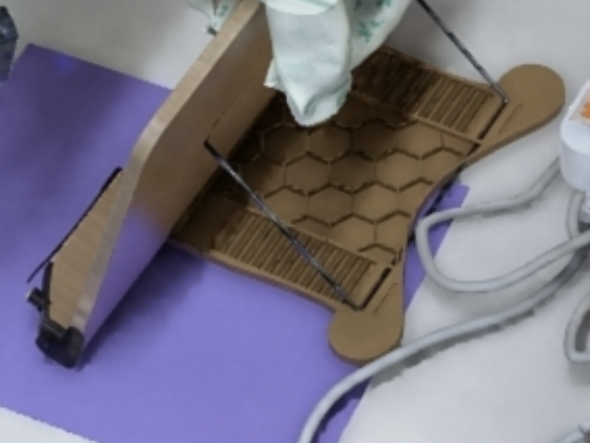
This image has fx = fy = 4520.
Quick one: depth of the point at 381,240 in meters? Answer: It's 2.75 m away.
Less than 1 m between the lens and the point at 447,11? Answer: no
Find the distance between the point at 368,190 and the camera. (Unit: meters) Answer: Looks like 2.78 m.
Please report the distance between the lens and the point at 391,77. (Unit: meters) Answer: Estimated at 2.83 m.
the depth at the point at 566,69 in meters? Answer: Maybe 2.83 m.
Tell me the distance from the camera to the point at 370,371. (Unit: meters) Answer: Roughly 2.67 m from the viewpoint.
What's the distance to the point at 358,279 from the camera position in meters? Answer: 2.73 m or so.
